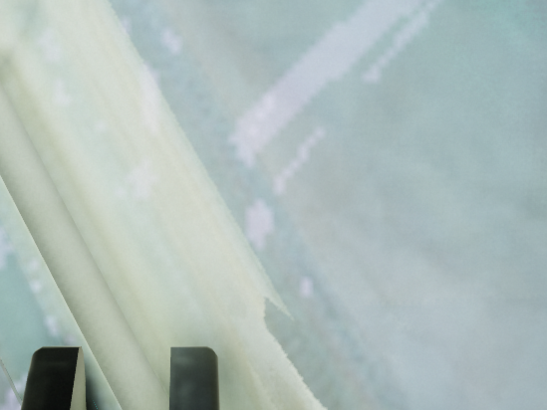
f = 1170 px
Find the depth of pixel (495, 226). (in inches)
4.4 in.
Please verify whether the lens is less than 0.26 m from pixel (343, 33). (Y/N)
Y.
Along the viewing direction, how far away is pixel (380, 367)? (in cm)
12.5 cm.
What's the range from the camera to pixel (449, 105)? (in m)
0.112 m.
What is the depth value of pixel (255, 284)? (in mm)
141 mm.
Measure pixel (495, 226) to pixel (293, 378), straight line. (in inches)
1.7 in.
